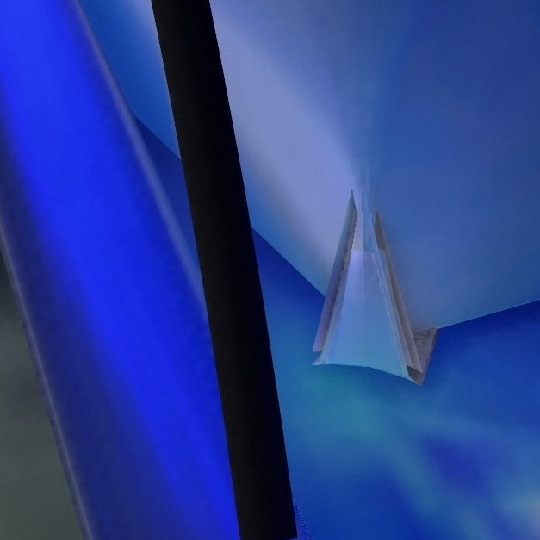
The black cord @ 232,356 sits 13.2 cm from the camera.
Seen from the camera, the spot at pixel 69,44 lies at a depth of 20.9 cm.
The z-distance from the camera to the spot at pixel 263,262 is 29.7 cm.
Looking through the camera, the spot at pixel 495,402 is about 27.2 cm away.
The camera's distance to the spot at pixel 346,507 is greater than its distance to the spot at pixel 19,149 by 6.2 cm.
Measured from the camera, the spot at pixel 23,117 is 19.6 cm away.
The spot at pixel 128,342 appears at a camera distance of 16.6 cm.
